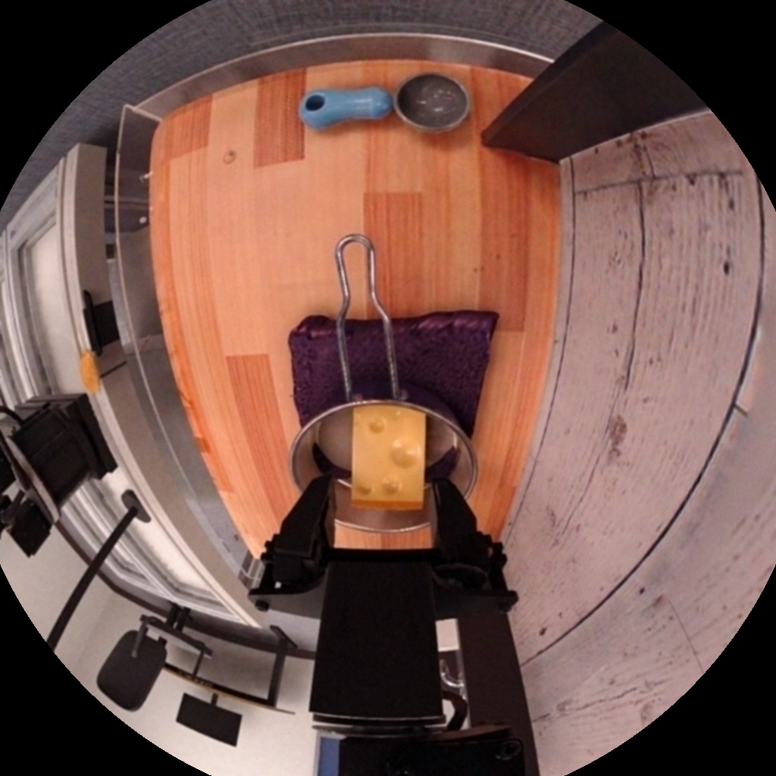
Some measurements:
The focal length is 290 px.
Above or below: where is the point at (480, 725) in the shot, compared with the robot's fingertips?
The point at (480, 725) appears below the robot's fingertips in the shot.
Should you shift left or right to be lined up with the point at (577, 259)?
The point at (577, 259)? right.
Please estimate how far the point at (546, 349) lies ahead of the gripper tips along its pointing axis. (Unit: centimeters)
Approx. 4.9 centimeters.
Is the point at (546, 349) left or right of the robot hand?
The answer is right.
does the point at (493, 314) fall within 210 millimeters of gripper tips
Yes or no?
yes
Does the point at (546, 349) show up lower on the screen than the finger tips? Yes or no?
No.
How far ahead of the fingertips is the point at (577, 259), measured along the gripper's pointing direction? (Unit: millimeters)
Around 32 millimeters to go.
